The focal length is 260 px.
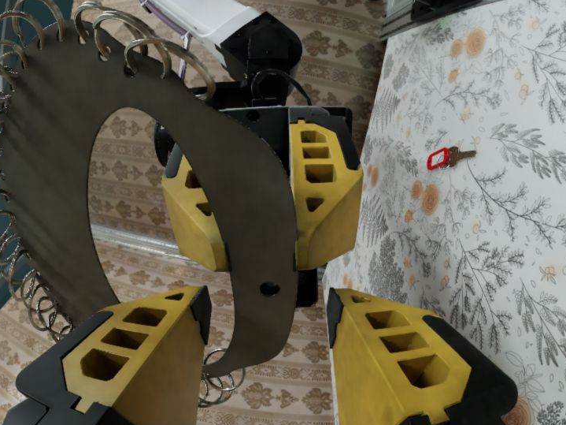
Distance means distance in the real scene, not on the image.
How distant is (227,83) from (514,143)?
254mm

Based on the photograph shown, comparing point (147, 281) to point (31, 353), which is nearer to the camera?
point (31, 353)

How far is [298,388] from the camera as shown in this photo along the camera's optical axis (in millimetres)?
511

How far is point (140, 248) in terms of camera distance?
81.5 centimetres

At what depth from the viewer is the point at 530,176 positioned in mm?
140

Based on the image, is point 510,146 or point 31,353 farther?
point 31,353

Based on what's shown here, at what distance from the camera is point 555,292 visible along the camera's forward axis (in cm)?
10.2

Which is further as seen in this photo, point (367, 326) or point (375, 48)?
point (375, 48)

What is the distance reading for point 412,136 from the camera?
0.359 metres

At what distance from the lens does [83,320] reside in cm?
9.6

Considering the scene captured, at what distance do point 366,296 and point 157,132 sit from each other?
203mm

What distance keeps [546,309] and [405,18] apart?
0.539m

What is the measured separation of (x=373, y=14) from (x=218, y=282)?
2.849 feet

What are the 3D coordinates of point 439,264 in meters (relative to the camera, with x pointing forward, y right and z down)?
(0.253, 0.173, 0.057)

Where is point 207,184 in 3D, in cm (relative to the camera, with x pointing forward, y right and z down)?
(6.4, -1.9, -0.7)

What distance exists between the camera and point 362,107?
0.622 meters

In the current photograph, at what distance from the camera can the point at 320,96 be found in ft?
2.019
